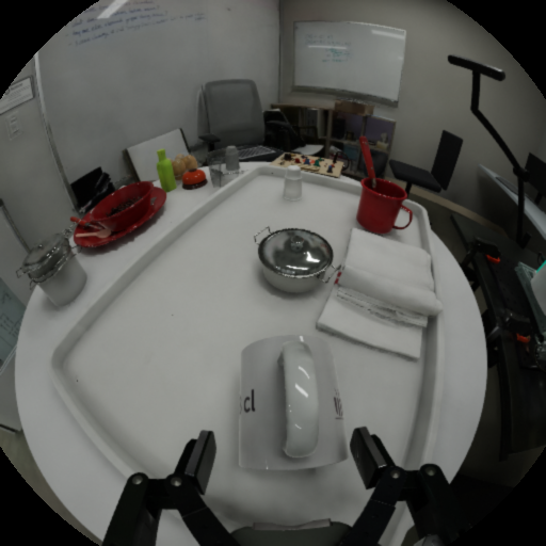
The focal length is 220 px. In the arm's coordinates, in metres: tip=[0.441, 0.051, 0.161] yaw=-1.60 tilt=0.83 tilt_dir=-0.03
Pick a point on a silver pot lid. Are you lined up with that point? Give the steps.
Silver pot lid: at (296, 251)
Spot straight below the gripper: (279, 432)
Gap right in the image ≈ 0.023 m
Gap up in the image ≈ 0.202 m
Image right, in the arm's axes = (cos(yaw), sin(yaw)) = (cos(-1.60), sin(-1.60)) = (-0.029, -1.000)
Image up, in the arm's axes = (-sin(yaw), cos(yaw)) = (1.000, -0.029)
Move = gap right × image right + gap up × image up = 0.023 × (-0.029, -1.000) + 0.202 × (1.000, -0.029) = (0.201, -0.029) m
New position = tip + move = (0.441, 0.051) + (0.201, -0.029) = (0.642, 0.022) m
Distance to move = √(0.201² + (-0.029)²) = 0.203 m
Lined up (within 0.02 m)? 0.203 ≥ 0.02, so no
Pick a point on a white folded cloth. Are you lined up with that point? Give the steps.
White folded cloth: at (394, 287)
Spot straight below the gripper: (279, 432)
Gap right in the image ≈ 0.141 m
Gap up in the image ≈ 0.146 m
Image right, in the arm's axes = (cos(yaw), sin(yaw)) = (cos(-1.60), sin(-1.60)) = (-0.029, -1.000)
Image up, in the arm's axes = (-sin(yaw), cos(yaw)) = (1.000, -0.029)
Move = gap right × image right + gap up × image up = 0.141 × (-0.029, -1.000) + 0.146 × (1.000, -0.029) = (0.142, -0.145) m
New position = tip + move = (0.441, 0.051) + (0.142, -0.145) = (0.583, -0.094) m
Distance to move = √(0.142² + (-0.145)²) = 0.203 m
Lined up (within 0.02 m)? 0.203 ≥ 0.02, so no
